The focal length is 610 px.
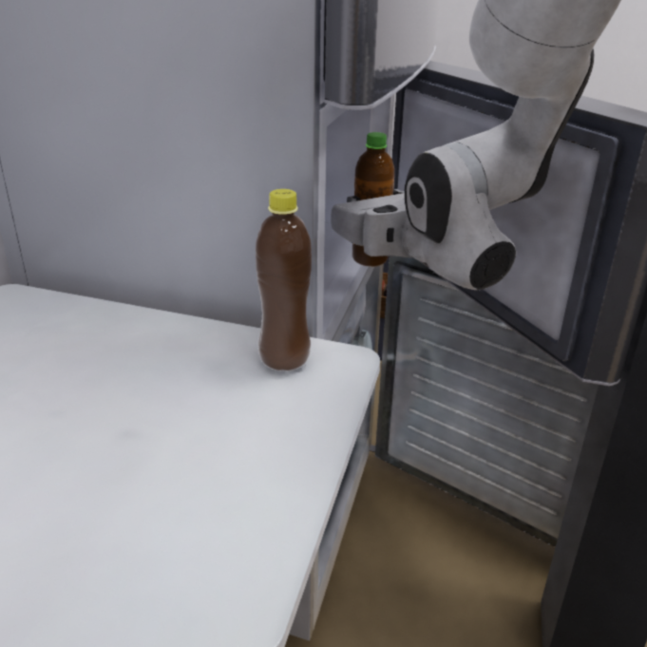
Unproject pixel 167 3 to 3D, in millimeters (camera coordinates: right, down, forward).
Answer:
(-180, -373, 660)

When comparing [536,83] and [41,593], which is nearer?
[41,593]

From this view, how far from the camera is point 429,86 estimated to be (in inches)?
40.06

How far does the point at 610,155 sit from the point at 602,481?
0.506 metres

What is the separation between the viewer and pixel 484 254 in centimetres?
71.5

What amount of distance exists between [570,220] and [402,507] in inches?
36.64

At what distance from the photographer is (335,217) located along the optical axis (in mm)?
872

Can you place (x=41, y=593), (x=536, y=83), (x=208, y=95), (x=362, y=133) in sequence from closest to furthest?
(x=41, y=593) → (x=536, y=83) → (x=208, y=95) → (x=362, y=133)

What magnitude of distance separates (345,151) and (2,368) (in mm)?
742

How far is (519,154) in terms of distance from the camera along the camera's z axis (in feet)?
2.359

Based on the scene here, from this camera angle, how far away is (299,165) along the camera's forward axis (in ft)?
2.363

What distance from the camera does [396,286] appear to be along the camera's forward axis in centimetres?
130.9

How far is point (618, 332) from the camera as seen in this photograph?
2.729ft

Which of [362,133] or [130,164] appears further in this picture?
[362,133]

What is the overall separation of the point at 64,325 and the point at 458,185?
553 millimetres

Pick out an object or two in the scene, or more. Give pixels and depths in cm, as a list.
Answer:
- amber drink bottle (367, 186): 92.1 cm
- dark brown drink bottle (291, 245): 65.6 cm

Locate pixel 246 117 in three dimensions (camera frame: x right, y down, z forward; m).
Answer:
(-0.093, -0.251, 0.707)

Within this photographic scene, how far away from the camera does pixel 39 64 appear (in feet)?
2.451
